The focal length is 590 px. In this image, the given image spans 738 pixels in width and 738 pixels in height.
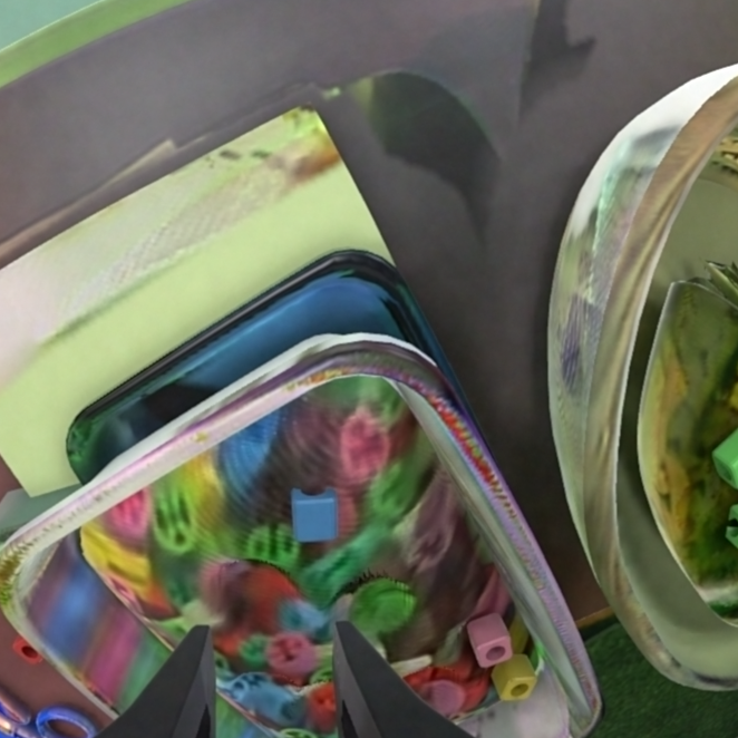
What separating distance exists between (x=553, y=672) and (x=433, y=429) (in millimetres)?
119

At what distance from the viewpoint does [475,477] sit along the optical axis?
123mm

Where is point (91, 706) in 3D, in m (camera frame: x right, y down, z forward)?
(-0.129, 0.164, 0.229)

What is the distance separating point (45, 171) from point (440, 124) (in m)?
0.126

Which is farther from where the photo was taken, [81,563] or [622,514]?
[622,514]

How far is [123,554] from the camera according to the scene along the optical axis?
142mm

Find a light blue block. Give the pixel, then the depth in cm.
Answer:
(307,525), 13.7 cm

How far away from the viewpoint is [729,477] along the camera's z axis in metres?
0.149

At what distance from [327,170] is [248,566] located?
11.4 centimetres

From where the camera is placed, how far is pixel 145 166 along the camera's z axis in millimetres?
164

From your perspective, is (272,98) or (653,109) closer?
(653,109)

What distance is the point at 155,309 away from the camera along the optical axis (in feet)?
0.553

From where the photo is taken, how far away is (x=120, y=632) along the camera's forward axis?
0.500 feet

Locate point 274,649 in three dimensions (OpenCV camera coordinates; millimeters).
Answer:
(-25, 80, 154)

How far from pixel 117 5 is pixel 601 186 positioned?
5.90 inches

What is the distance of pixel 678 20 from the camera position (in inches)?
6.82

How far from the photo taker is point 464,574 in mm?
163

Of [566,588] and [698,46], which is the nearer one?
[698,46]
